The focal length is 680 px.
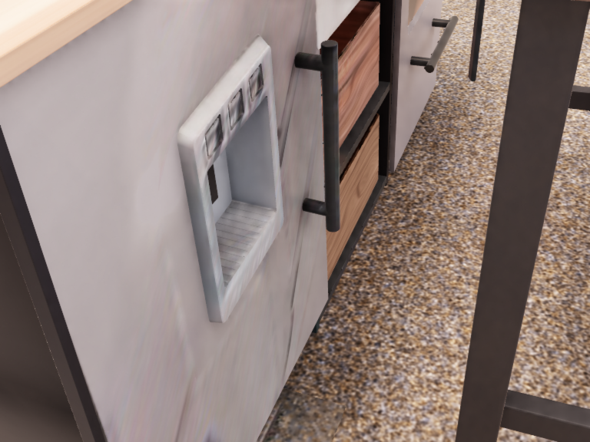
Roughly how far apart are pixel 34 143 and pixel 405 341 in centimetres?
60.1

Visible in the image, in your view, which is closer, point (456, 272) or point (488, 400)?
point (488, 400)

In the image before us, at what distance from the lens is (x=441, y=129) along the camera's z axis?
1.228 m

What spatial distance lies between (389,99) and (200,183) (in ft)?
1.961

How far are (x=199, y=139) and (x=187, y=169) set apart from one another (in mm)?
23

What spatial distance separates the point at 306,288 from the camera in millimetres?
743

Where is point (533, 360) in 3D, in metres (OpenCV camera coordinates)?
(0.281, 0.164, 0.803)

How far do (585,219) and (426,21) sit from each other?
0.403 metres

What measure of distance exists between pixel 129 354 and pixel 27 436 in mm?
156

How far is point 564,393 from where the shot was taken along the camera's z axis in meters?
0.764

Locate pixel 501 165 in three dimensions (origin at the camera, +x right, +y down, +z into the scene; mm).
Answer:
(131, -35, 431)

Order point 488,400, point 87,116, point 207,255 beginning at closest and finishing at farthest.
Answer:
point 87,116, point 207,255, point 488,400

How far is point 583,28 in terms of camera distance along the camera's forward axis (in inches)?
14.36

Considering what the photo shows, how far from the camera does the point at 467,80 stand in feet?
4.504

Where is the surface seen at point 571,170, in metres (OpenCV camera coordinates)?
(0.448, -0.082, 1.105)

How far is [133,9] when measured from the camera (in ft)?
1.226

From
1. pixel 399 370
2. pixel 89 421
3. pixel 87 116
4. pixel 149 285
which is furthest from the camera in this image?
pixel 399 370

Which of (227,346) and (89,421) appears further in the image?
(227,346)

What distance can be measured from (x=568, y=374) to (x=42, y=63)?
0.682 meters

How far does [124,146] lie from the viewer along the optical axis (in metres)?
0.394

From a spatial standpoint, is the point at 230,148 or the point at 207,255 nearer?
the point at 207,255

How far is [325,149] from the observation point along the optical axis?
62.4 cm

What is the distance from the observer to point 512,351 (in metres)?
0.523
